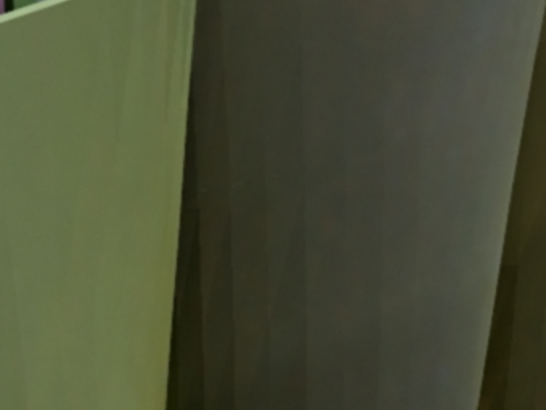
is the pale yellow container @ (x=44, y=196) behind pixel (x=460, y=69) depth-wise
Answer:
no
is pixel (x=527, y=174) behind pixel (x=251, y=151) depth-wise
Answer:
yes
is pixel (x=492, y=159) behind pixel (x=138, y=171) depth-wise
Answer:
yes
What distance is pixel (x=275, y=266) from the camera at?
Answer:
203mm
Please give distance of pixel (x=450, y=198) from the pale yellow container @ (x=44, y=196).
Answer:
64mm
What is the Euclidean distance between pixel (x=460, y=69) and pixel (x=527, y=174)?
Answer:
36mm
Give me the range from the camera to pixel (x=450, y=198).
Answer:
215mm
